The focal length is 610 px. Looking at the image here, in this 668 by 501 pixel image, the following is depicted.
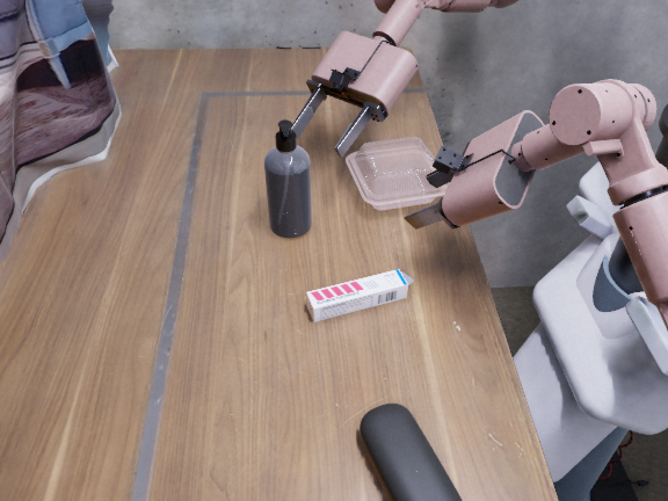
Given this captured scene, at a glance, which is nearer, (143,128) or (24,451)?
(24,451)

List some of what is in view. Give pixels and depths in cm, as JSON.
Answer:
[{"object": "dark glasses case", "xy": [413, 466], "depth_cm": 66.2}, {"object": "dispenser bottle", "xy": [283, 220], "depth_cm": 96.1}]

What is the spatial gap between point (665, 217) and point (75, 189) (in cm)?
92.4

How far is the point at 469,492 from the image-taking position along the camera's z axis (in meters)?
0.681

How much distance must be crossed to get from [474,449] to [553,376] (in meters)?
0.500

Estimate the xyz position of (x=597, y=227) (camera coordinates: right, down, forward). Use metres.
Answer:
(0.469, -0.040, 1.075)

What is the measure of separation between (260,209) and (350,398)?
40.3 centimetres

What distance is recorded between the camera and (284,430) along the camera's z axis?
73.7 centimetres

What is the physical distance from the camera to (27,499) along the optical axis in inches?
26.63

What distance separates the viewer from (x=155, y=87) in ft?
4.429

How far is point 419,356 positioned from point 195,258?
14.99 inches

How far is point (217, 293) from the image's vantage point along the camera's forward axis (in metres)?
0.900

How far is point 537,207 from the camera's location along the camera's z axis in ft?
6.197

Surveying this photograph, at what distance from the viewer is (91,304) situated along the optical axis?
0.885 m

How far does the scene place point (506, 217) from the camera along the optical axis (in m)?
1.909

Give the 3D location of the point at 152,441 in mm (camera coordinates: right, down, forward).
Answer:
(-214, 225, 727)

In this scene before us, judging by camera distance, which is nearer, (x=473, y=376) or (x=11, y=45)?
(x=473, y=376)
